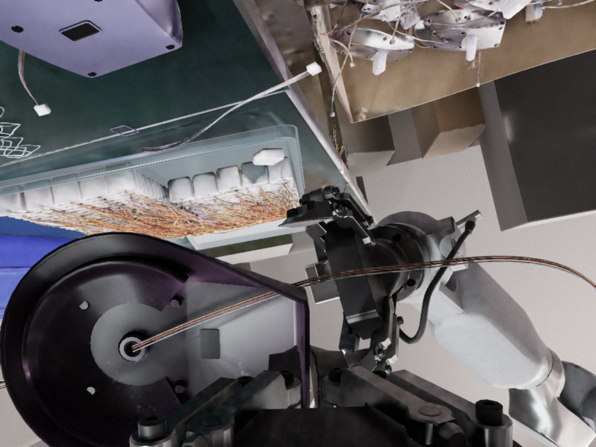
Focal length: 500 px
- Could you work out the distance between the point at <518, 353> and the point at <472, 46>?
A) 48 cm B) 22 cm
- A) 48 cm
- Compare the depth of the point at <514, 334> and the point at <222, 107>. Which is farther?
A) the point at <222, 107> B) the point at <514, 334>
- B) the point at <514, 334>
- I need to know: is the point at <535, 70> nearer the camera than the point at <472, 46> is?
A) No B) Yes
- A) No
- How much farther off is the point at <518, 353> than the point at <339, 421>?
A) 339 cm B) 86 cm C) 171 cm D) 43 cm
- D) 43 cm
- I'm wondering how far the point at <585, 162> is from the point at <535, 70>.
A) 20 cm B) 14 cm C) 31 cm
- C) 31 cm
